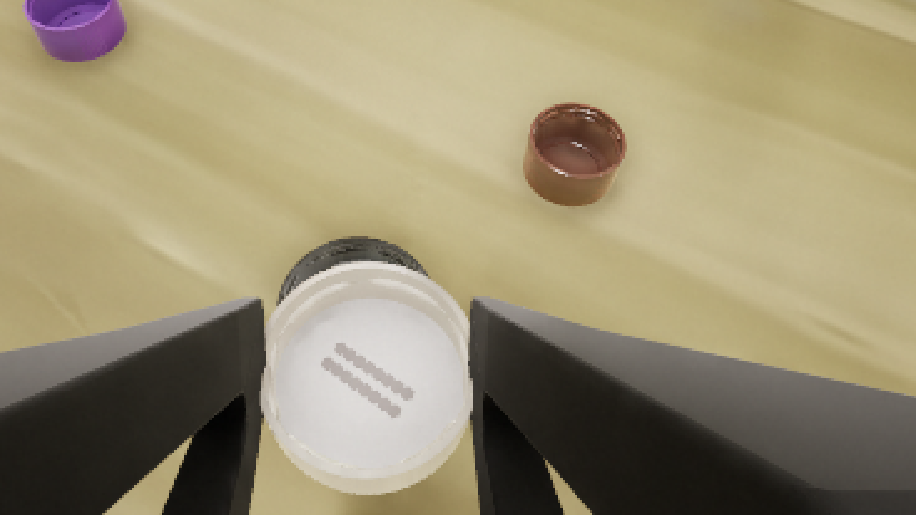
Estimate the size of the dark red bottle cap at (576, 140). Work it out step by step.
Real span ≈ 3.3 cm
Endpoints: (556, 203), (589, 104)
Span in the image = √((589 − 556)² + (203 − 104)²) = 104 px
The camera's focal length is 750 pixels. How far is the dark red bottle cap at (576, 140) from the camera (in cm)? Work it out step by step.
Depth = focal length × real span / span in the image = 750 × 3.3 / 104 = 23.8 cm
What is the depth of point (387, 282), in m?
0.110
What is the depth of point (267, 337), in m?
0.102
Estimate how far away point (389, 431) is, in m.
0.105
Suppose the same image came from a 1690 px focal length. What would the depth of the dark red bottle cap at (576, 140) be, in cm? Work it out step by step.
Depth = focal length × real span / span in the image = 1690 × 3.3 / 104 = 53.6 cm
